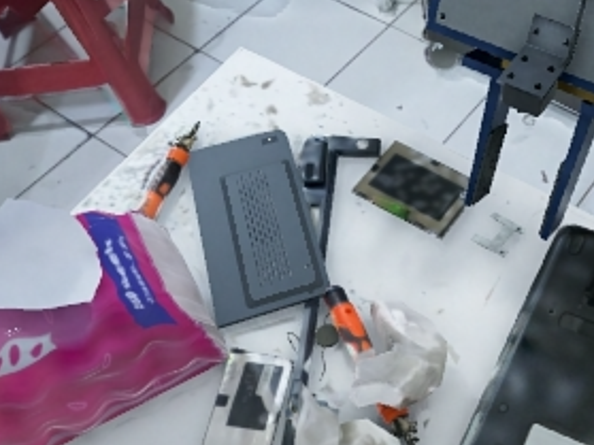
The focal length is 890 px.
The camera depth at the crumpled tissue near <424, 352> is 53.0 centimetres.
Measured point to point, the dark grey vented cover near <269, 258> and the flat rectangular panel near <411, 171> are 12.5 centimetres apart.
Relative to the camera, the flat rectangular panel near <411, 171> sits at a depth of 65.6 centimetres.
